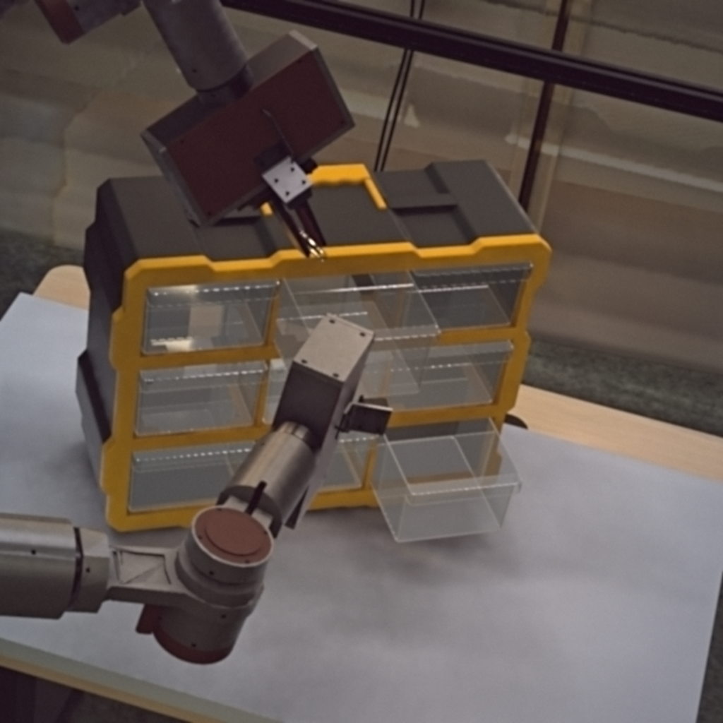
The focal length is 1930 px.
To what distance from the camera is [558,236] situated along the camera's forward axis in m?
3.44

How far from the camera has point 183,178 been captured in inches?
59.80

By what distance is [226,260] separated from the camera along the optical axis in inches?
66.76

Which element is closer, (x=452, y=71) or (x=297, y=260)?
(x=297, y=260)

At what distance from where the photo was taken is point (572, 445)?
2.05 m

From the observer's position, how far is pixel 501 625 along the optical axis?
1818 mm

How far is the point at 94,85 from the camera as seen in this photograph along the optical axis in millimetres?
3266

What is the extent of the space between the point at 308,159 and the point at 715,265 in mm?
1981

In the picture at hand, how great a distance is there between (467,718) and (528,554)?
23.4 cm

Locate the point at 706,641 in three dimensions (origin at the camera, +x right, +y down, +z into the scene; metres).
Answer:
(0.329, 0.267, 1.839)

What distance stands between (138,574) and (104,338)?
0.44m

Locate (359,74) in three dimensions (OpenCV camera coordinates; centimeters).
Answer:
(-0.4, -47.1, 316.9)

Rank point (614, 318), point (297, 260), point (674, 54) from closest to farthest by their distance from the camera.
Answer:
point (297, 260) → point (674, 54) → point (614, 318)

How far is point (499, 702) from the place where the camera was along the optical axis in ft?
5.71

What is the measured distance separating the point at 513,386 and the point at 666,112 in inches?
53.28

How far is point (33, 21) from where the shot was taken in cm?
321.4

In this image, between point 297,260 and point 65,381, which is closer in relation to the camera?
point 297,260

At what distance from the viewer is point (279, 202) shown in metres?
1.58

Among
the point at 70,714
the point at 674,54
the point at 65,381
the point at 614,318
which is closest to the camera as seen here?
the point at 65,381

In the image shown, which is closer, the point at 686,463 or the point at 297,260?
the point at 297,260

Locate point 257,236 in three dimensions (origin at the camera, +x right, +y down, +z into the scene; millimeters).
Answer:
(-93, -112, 1732)

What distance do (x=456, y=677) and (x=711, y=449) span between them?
500 millimetres

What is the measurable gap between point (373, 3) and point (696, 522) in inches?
54.13
